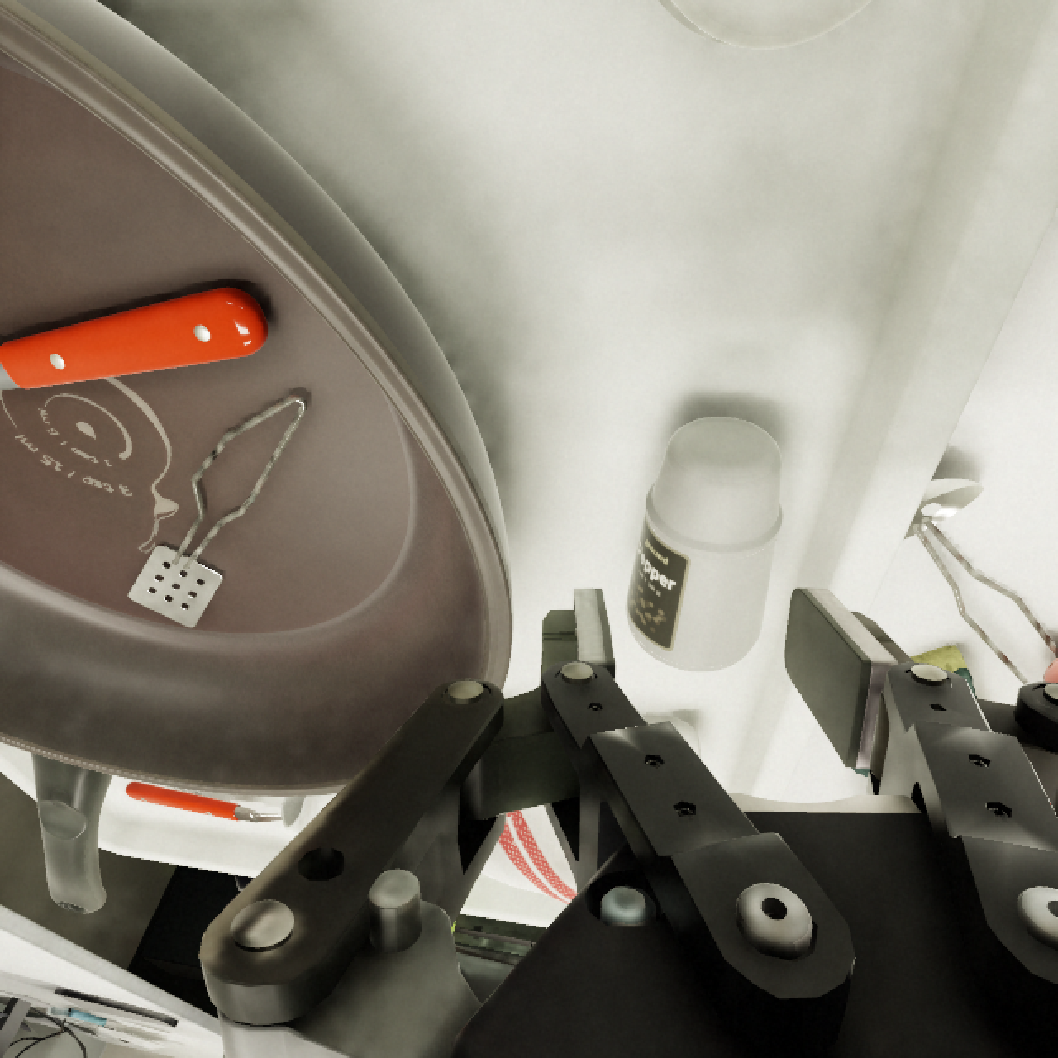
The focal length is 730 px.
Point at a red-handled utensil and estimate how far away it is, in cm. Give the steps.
Location: (223, 318)
Edges: (126, 311), (136, 373)
Span in pixels = sqrt((136 - 126)^2 + (373 - 311)^2) = 63 px
Physical span: about 1.7 cm
Depth = focal length * physical span / span in pixels = 730 * 1.7 / 63 = 19.7 cm
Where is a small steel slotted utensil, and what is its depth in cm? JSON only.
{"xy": [166, 589], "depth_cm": 29.5}
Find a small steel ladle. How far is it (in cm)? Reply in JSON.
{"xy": [949, 495], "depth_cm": 21.1}
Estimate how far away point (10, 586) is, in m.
0.32
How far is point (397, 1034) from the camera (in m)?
0.07
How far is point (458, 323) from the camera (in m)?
0.19
